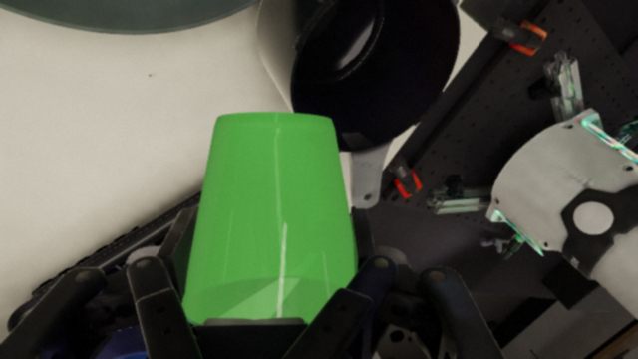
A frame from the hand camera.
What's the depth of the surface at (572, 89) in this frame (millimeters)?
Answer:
Roughly 506 millimeters.
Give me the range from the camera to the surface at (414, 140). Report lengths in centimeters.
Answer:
Around 50 centimeters.
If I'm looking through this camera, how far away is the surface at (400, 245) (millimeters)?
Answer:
About 645 millimeters from the camera.
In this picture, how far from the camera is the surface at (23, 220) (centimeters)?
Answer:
I'd estimate 30 centimeters.
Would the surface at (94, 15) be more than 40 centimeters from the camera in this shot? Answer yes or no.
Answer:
No.
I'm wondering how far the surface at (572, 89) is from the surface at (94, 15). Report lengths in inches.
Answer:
The distance is about 20 inches.
